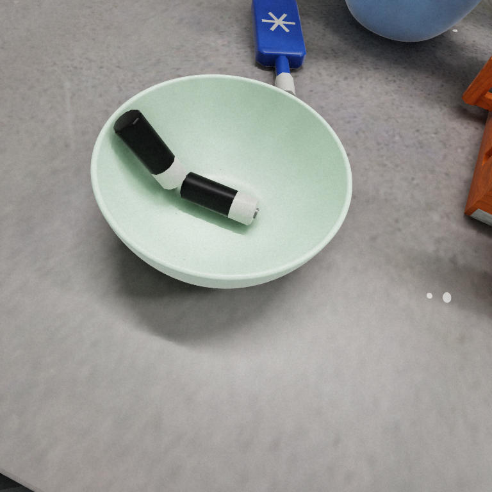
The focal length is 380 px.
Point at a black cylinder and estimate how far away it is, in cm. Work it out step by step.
Location: (131, 124)
Edges: (121, 114), (177, 186)
Size in the image = sqrt((177 - 121)^2 + (186 - 114)^2) = 91 px
True size ≈ 4.6 cm
Distance from the camera = focal length * true size / size in the image = 380 * 4.6 / 91 = 19.2 cm
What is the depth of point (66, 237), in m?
0.213
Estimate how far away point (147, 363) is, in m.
0.186
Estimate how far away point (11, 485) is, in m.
0.246
